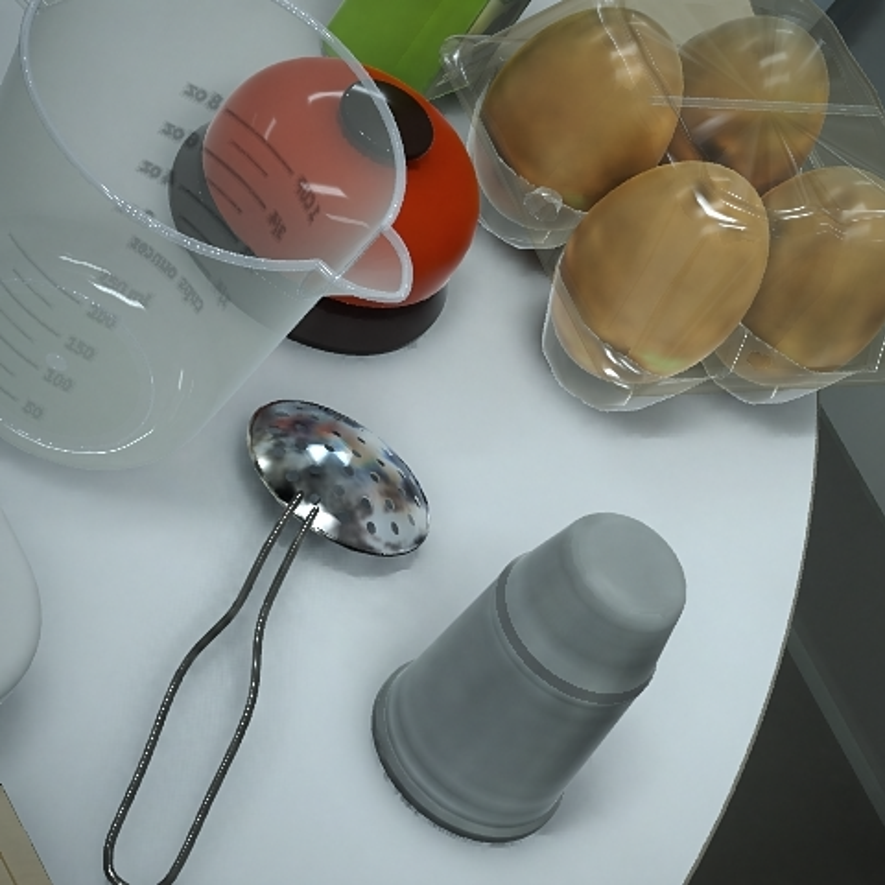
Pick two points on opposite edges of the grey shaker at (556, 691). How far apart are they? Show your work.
True size: about 3.9 cm
Opposite edges: (470, 605), (604, 739)
Apparent size = sqrt((604 - 470)^2 + (739 - 605)^2) = 190 px
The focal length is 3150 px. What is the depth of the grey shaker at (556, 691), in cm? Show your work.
Distance = focal length * true size / apparent size = 3150 * 3.9 / 190 = 64.7 cm
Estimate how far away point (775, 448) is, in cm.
78.1
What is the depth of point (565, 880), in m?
0.66
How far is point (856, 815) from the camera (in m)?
1.81
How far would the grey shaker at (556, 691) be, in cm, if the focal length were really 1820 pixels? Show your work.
Distance = focal length * true size / apparent size = 1820 * 3.9 / 190 = 37.4 cm
